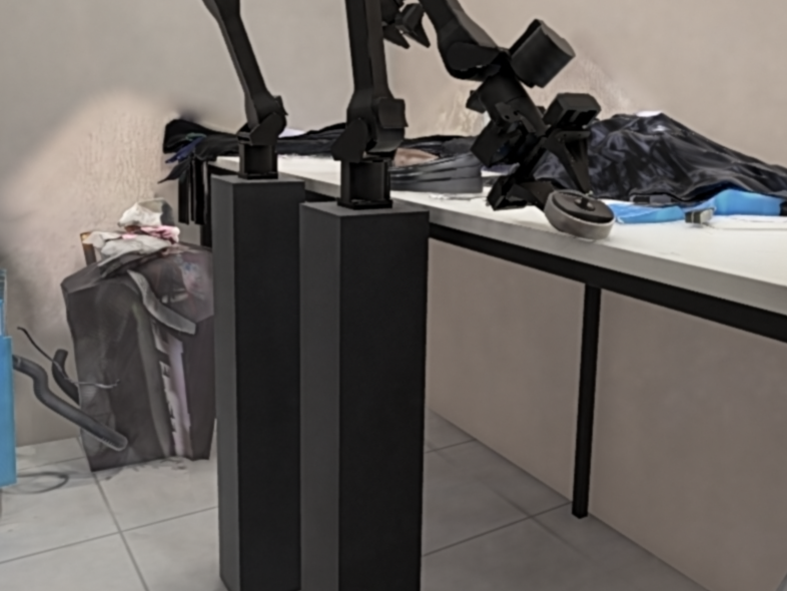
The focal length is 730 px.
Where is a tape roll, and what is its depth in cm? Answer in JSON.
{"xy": [580, 215], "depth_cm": 83.0}
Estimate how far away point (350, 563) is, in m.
1.065
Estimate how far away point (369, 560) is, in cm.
108.4
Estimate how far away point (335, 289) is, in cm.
100.1
